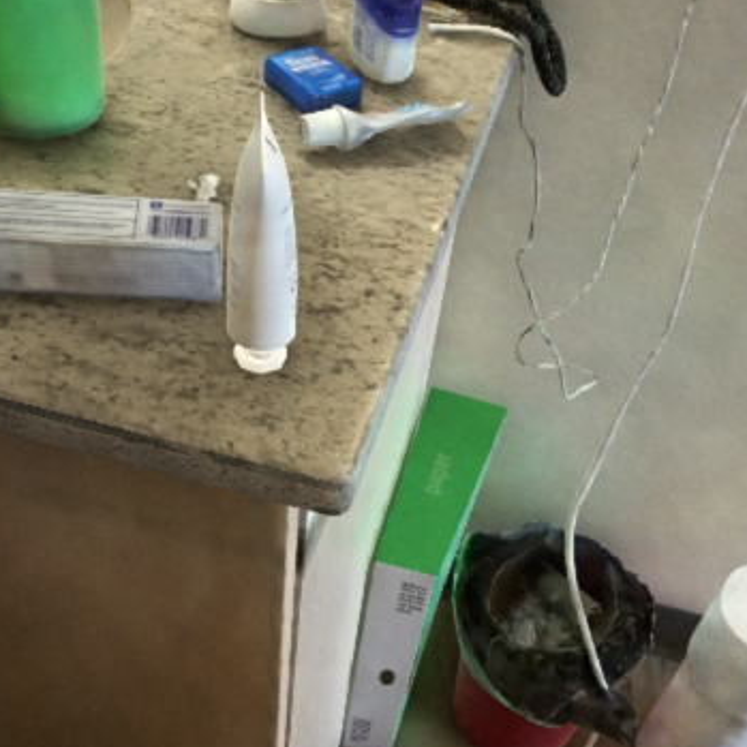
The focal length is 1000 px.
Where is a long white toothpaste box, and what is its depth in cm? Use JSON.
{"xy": [150, 247], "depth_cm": 43.3}
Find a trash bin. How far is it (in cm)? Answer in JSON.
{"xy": [538, 709], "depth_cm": 102.5}
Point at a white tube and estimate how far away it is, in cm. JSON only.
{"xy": [270, 253], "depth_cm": 37.8}
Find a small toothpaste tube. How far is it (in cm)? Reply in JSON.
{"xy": [414, 112], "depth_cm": 55.1}
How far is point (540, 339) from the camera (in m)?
1.058
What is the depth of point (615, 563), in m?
1.163
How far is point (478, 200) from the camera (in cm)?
95.3
